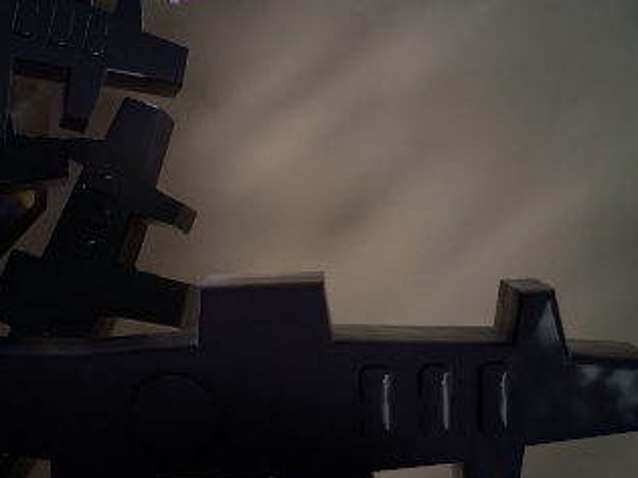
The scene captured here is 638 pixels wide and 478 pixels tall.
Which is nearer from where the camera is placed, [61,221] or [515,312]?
[515,312]

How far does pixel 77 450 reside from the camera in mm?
96

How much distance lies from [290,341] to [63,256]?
0.296 feet

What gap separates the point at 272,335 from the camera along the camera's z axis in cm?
9.6

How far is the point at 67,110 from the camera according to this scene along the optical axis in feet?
0.541

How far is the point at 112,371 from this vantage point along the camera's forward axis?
96mm

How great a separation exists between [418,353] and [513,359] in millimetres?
11

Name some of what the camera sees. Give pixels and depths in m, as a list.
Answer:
- black toy gun (260,377): 0.096 m

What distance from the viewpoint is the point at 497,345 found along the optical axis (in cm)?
9.7

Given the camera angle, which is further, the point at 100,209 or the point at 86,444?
the point at 100,209

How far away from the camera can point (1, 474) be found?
0.536ft

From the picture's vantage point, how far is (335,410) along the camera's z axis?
96 mm

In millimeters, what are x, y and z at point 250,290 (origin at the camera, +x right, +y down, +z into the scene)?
(-8, 6, 95)

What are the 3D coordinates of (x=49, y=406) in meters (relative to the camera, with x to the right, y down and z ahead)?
(-0.032, 0.020, 0.096)

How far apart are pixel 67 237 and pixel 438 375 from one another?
0.332 ft

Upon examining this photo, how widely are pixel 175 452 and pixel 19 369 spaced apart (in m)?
0.021

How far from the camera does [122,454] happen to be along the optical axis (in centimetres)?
9.6
